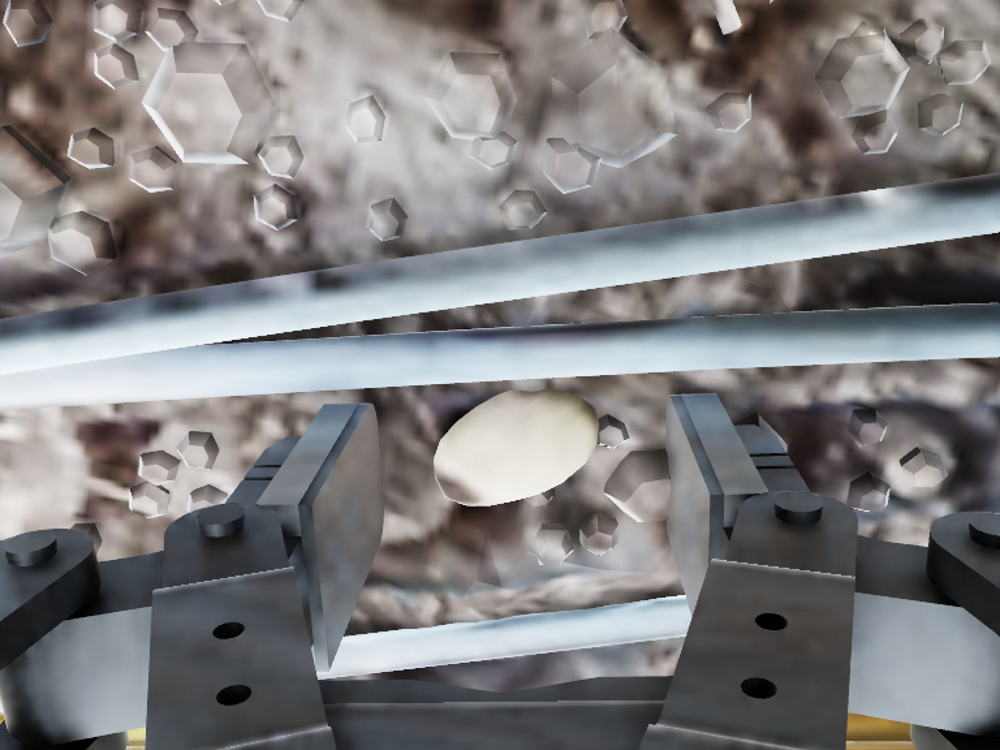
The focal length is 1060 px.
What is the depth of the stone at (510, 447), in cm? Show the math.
Actual size ≈ 2.5 cm
Opposite edges: (438, 484), (592, 407)
Size in pixels = √((592 - 438)² + (484 - 407)²) = 172 px
Distance = focal length · actual size / size in pixels = 1060 · 2.5 / 172 = 15.4 cm
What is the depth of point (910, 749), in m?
0.132
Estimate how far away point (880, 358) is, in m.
0.144
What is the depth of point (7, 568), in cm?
10.7
